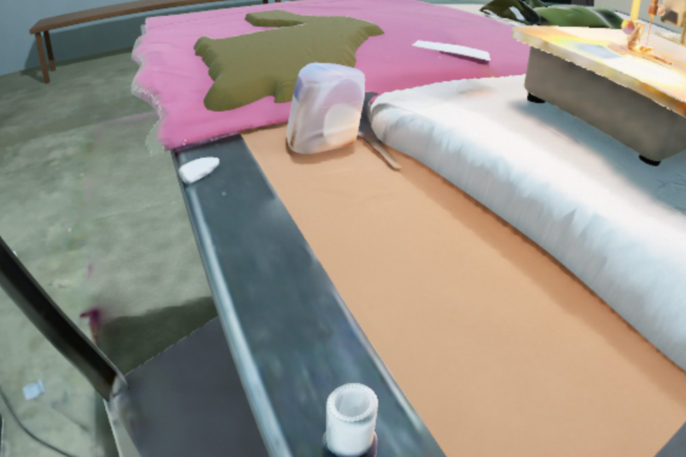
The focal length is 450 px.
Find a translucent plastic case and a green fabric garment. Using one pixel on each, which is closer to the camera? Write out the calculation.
Translucent plastic case: pixel (331, 123), depth ≈ 32.4 cm
Green fabric garment: pixel (299, 44), depth ≈ 53.6 cm
Compare the depths: 32.4 < 53.6
Closer to the camera: translucent plastic case
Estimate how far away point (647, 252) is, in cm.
18.0
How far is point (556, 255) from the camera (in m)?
0.23
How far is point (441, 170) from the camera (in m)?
0.30
